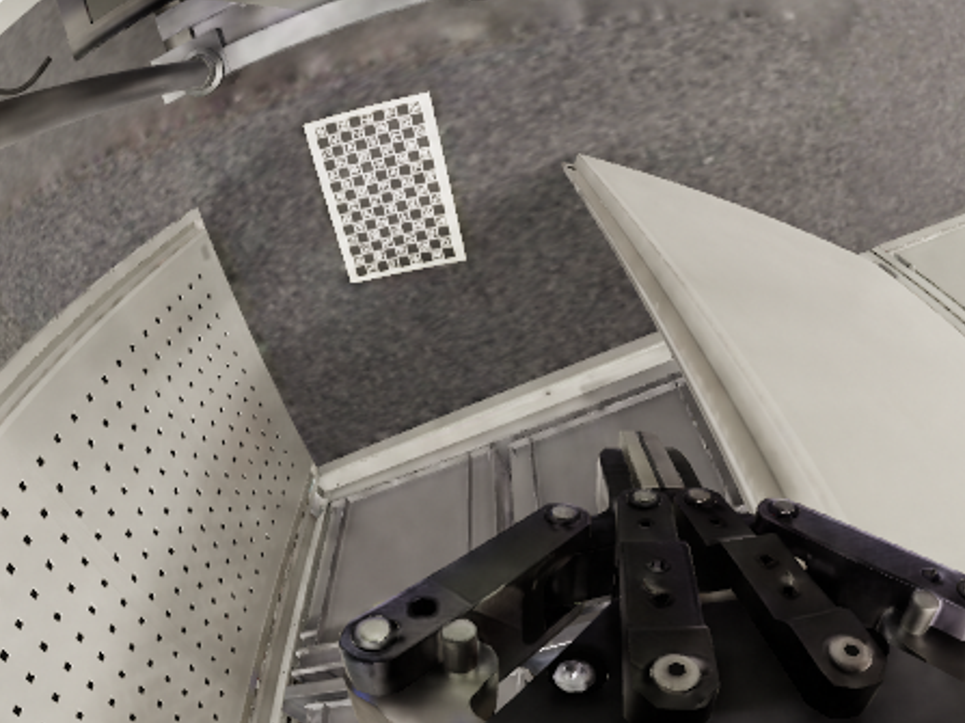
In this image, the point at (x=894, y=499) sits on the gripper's right.
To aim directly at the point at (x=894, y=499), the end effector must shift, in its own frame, down.
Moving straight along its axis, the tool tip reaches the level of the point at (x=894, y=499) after 0.05 m.
